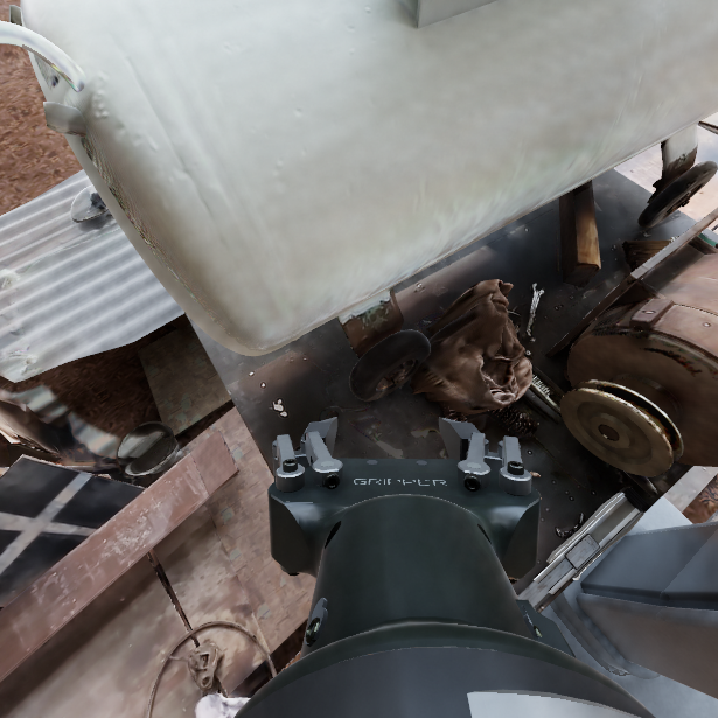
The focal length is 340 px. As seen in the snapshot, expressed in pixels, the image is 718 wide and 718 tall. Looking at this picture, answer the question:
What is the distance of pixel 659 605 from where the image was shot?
0.489 m

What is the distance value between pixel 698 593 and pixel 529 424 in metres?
0.284

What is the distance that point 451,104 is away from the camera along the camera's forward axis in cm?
22.1

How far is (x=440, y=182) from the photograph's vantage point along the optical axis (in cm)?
24.6

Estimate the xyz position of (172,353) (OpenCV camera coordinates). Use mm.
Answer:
(-731, -25, 1336)

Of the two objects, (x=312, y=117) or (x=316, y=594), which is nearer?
(x=316, y=594)

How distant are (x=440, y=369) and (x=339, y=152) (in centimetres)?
25.3

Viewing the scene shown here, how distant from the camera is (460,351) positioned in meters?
0.390

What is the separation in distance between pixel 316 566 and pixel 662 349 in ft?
1.174

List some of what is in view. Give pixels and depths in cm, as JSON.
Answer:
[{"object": "brown rag", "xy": [481, 346], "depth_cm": 38.7}, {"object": "rusty electric motor", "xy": [631, 394], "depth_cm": 31.1}, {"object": "brown wooden block", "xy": [571, 207], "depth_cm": 54.3}, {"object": "rusty ribbed tube", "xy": [529, 424], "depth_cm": 41.5}]

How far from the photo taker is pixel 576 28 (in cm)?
23.9

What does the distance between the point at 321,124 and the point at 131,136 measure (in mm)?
97

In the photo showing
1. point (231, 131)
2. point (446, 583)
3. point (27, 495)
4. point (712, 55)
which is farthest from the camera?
point (27, 495)

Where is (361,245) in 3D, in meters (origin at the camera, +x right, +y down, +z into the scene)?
(0.002, -0.081, 0.244)

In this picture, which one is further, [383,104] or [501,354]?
[501,354]

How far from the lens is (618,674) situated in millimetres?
684

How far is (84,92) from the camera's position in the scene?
0.531 feet

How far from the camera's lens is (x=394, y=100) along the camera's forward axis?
0.675ft
